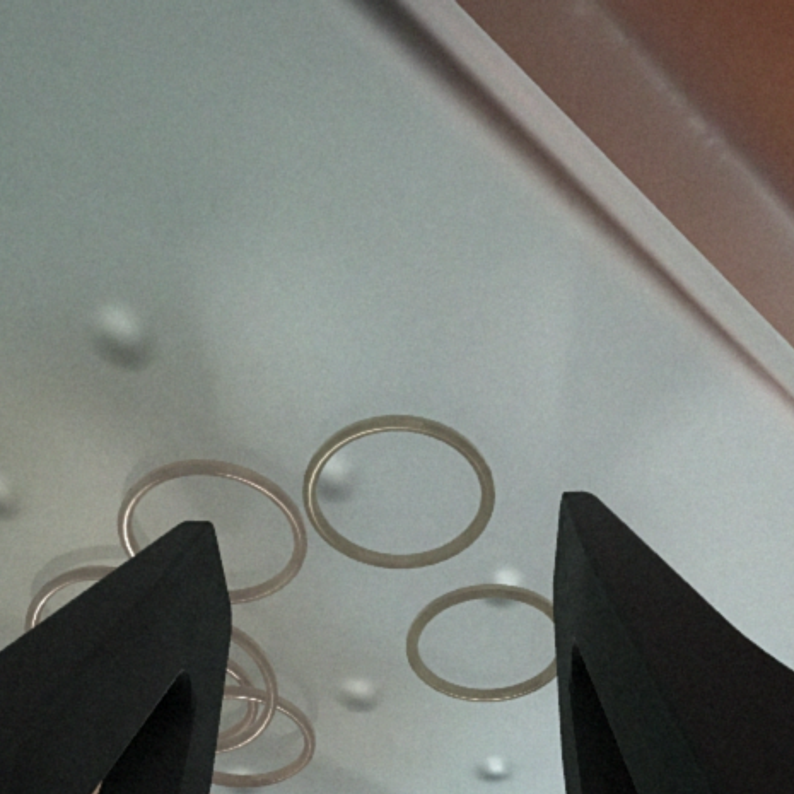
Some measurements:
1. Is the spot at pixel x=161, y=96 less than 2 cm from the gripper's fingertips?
no
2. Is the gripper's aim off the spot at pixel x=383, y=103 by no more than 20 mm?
no
